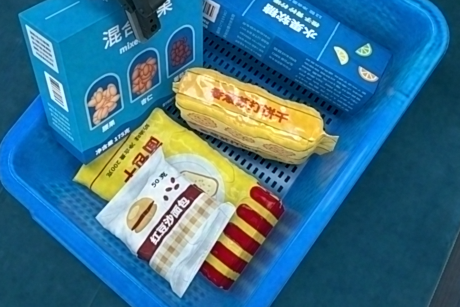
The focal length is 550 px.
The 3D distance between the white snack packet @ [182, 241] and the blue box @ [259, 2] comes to 9.1 inches.
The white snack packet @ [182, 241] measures 3.8 inches across.
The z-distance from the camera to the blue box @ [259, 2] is 20.7 inches.
